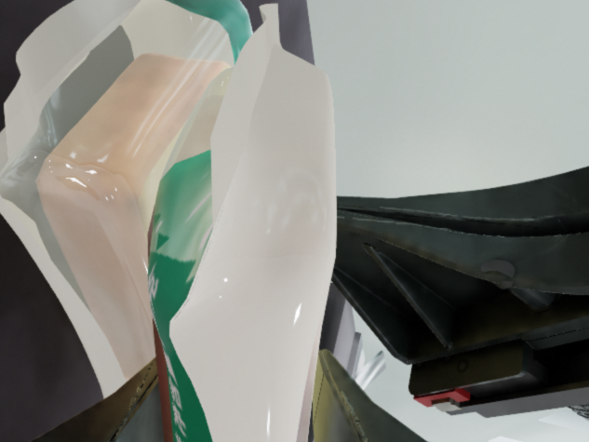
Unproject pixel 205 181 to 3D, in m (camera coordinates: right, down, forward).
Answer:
(-0.014, -0.006, 0.091)

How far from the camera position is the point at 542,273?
17.6cm

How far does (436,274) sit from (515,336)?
32 mm

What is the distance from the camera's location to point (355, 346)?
3.718 feet

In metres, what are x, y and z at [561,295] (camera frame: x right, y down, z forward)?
(0.082, 0.023, 0.186)

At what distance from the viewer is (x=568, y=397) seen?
0.620ft

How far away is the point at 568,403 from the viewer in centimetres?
19.2

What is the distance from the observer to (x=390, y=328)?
0.751 feet

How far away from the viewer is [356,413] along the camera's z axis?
0.10 metres

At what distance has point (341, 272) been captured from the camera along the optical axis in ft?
0.73

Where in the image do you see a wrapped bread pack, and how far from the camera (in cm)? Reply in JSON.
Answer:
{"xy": [255, 361], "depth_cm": 9.3}

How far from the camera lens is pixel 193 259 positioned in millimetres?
74

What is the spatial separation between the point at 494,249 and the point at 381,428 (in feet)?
0.35

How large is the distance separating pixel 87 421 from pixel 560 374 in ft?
0.54

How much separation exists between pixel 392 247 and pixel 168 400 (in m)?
0.11
